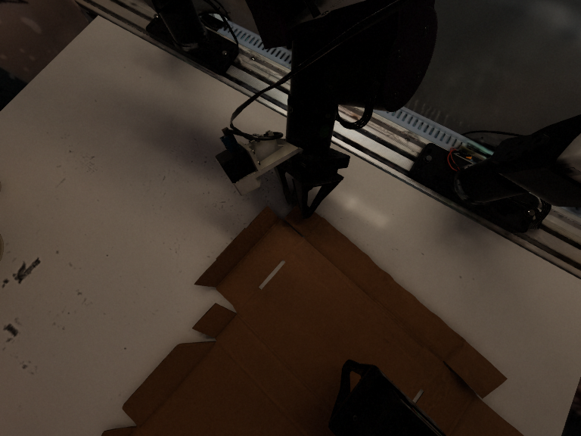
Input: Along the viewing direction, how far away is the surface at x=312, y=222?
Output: 29.5 cm.
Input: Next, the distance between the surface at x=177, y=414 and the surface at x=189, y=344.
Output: 10.3 cm.
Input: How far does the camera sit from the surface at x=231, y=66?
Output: 36.4 cm.
